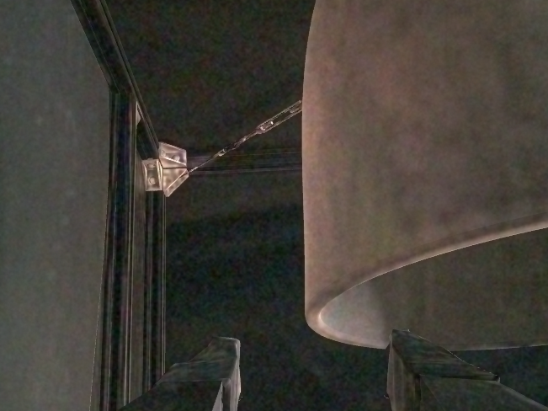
[request] how far do I still have to push forward to be even with the spot at x=71, y=305
(A) 151 mm
(B) 286 mm
[reply] B
[request] How far should you strafe to line up with the spot at x=71, y=305?
(A) left 158 mm
(B) right 158 mm
[reply] A
[request] In this wrist-cam shot, is the spot at x=405, y=54 right of the fingers?
(A) Yes
(B) No
[reply] A
[request] What's the approach distance from the fingertips to the spot at x=405, y=54?
[reply] 10 mm
